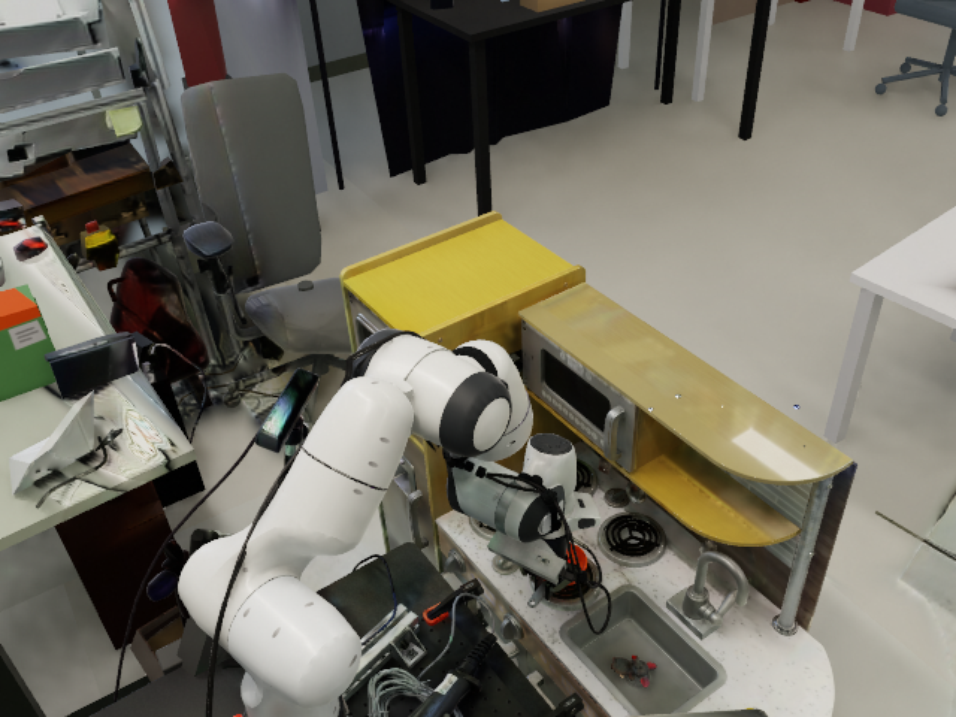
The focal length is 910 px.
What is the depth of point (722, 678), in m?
1.536
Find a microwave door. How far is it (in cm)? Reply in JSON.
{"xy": [589, 405], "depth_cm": 163.3}
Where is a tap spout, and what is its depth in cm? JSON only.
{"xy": [714, 556], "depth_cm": 150.8}
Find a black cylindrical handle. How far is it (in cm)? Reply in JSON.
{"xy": [444, 705], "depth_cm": 131.9}
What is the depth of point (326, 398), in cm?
306.0
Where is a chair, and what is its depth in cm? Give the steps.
Location: (268, 138)
Endpoints: (223, 79), (285, 373)
Span in the image = √((285 - 223)² + (373 - 79)²) = 300 px
Actual span ≈ 94.7 cm
Depth = focal length × actual span / span in the image = 910 × 94.7 / 300 = 287.3 cm
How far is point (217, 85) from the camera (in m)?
2.630
